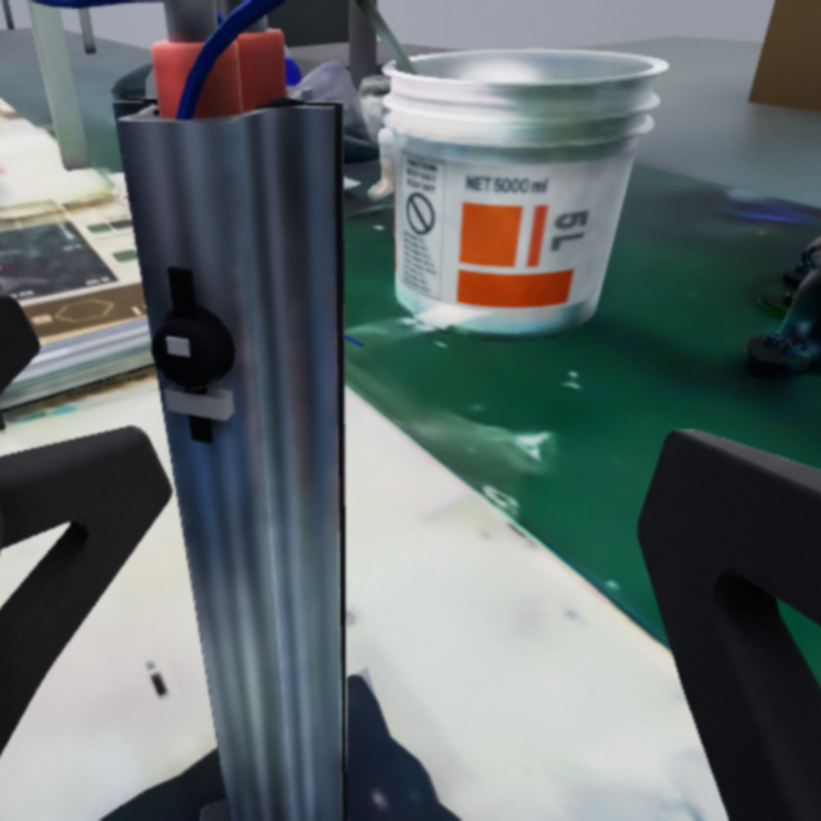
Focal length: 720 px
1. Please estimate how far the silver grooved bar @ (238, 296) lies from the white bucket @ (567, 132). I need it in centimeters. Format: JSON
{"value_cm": 47.3}
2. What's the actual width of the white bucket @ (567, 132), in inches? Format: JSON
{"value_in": 7.7}
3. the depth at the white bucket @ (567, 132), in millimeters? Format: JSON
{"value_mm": 510}
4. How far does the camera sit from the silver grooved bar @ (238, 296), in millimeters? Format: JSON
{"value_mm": 119}
